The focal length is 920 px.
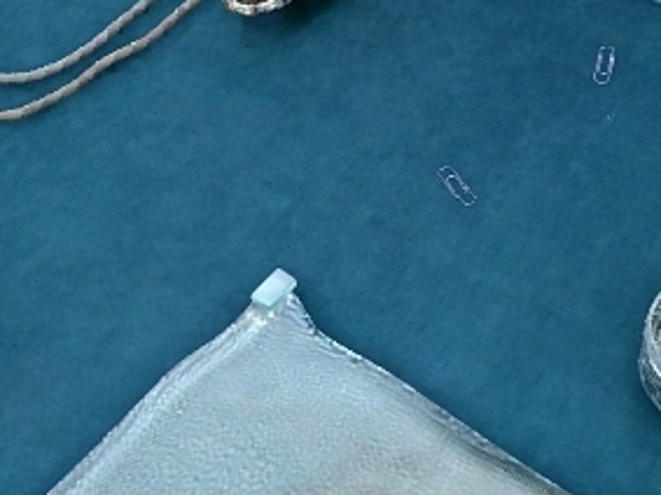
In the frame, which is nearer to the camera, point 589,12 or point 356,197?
point 356,197

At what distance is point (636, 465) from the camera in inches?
14.61

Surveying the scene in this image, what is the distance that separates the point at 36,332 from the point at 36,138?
0.136 m

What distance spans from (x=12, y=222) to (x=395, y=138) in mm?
213

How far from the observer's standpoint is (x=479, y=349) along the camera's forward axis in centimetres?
41.3

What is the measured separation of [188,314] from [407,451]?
141 millimetres

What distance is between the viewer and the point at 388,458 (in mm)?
361

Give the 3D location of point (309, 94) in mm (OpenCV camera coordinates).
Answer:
(-12, -86, 523)

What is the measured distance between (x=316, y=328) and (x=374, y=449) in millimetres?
84

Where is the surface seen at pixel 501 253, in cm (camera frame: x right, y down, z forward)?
(8.1, 0.3, 44.1)

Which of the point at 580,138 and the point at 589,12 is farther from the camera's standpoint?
the point at 589,12

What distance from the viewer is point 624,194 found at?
17.68 inches

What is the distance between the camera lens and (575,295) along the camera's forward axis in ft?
1.382

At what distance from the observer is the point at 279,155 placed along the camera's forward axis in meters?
0.500

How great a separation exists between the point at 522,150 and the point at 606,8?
4.48 inches

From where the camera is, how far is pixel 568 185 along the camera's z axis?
0.458m

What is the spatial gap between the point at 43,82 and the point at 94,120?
5.4 cm

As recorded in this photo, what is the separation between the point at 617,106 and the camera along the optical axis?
1.582 ft

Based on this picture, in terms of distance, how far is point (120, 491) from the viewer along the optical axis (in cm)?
36.4

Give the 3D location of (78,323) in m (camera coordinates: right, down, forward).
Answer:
(-0.126, 0.038, 0.456)
